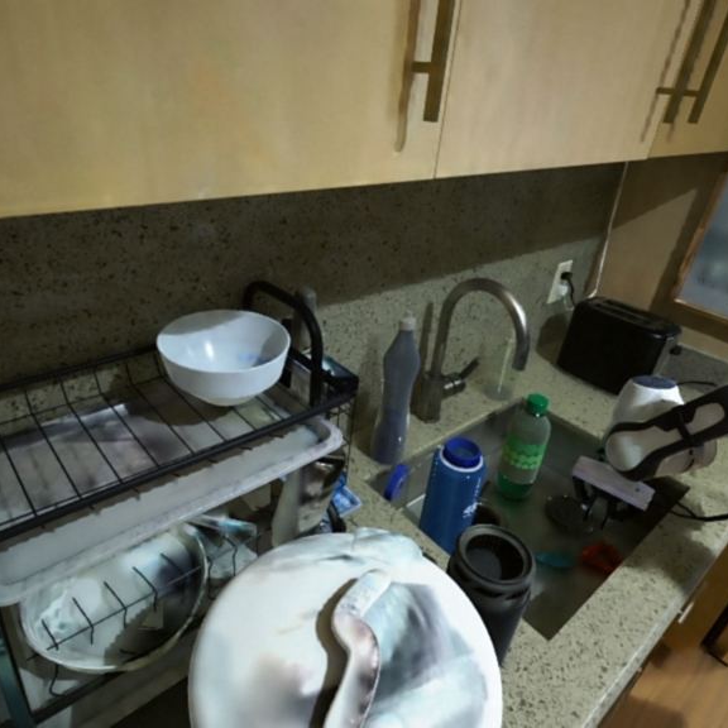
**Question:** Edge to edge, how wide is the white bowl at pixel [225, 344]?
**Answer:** About 5.5 in.

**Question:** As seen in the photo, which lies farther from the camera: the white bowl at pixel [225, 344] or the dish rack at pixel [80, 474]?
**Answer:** The white bowl.

